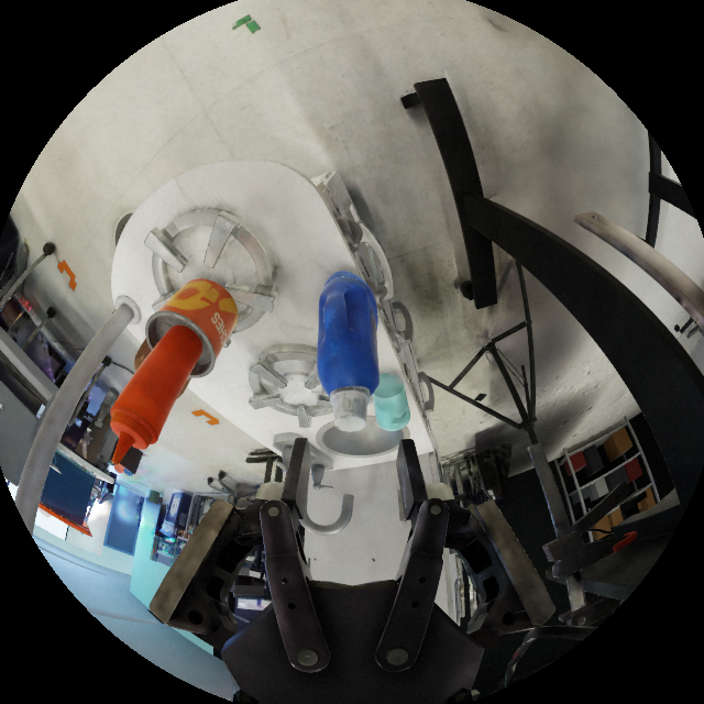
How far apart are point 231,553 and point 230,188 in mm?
234

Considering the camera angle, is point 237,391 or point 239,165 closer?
point 239,165

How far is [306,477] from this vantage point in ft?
0.38

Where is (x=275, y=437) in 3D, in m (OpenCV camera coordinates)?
(-0.134, 0.149, 0.416)

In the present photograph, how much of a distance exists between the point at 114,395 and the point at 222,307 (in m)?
1.70

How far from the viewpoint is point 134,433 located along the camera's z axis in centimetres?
9.7

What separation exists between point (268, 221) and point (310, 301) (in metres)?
0.09

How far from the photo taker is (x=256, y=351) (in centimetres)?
27.9

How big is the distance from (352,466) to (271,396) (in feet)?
1.04

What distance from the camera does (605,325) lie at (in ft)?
0.55

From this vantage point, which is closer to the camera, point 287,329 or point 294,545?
point 294,545

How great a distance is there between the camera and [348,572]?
36.5 cm

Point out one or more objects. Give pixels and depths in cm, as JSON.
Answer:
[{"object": "red sauce bottle", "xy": [167, 373], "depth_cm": 13.0}, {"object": "mint green cup", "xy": [386, 395], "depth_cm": 28.1}, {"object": "blue detergent bottle", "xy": [351, 318], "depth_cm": 17.7}, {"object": "tap spout", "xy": [309, 526], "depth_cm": 35.2}]

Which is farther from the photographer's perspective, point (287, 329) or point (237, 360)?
point (237, 360)

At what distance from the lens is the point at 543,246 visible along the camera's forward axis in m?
0.24

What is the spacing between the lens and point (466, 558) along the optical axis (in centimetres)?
7.8

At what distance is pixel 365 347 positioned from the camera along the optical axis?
158mm

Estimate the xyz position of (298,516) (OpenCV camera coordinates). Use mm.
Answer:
(-24, 74, 97)
